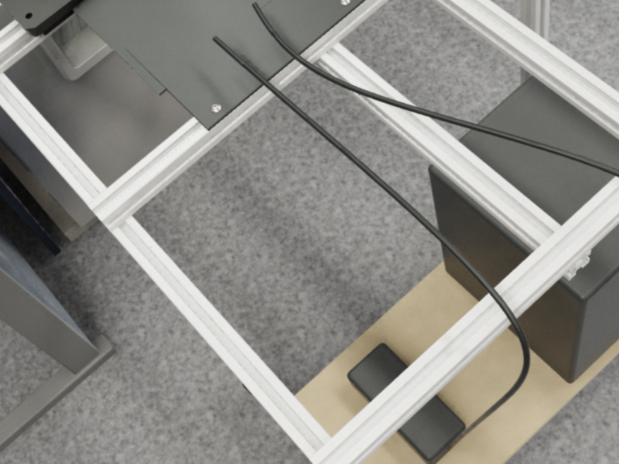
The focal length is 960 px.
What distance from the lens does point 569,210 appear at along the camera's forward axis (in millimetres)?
907

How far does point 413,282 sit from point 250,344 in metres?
0.233

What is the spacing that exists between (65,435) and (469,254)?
606 millimetres

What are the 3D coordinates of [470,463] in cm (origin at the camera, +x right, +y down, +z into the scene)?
(18.1, 26.0, 108.2)

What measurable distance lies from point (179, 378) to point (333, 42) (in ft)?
2.193

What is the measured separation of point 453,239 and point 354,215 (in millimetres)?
303

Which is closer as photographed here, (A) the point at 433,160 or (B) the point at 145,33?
(A) the point at 433,160

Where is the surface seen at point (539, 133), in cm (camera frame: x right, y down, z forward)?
(22.6, -9.7, 94.9)

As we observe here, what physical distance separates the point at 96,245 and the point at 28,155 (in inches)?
8.87

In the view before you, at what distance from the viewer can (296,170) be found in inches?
54.91

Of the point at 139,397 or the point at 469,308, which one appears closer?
the point at 469,308

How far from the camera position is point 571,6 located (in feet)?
4.675

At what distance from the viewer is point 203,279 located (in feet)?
4.420

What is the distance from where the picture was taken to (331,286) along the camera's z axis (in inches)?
51.37

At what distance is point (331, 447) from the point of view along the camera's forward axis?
23.48 inches

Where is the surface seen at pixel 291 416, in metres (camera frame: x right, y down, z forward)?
(-0.012, 0.122, 0.637)

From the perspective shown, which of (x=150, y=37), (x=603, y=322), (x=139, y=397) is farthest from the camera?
(x=139, y=397)

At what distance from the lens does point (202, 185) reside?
4.642 feet

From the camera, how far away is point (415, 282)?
1.284 metres

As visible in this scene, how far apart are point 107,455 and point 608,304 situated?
0.680 meters

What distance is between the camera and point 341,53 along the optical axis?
749 mm

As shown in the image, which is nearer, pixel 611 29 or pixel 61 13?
pixel 61 13

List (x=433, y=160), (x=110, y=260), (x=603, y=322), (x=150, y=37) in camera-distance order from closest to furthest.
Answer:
(x=433, y=160) < (x=150, y=37) < (x=603, y=322) < (x=110, y=260)
